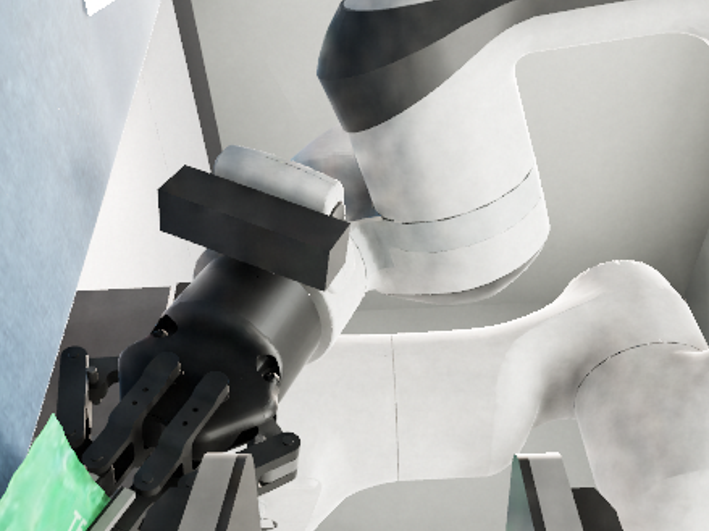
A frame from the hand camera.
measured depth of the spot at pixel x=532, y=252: 0.459 m
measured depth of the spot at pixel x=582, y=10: 0.400 m
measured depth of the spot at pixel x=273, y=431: 0.385 m
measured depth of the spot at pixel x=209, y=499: 0.114 m
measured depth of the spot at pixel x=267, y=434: 0.383 m
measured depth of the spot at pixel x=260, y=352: 0.401 m
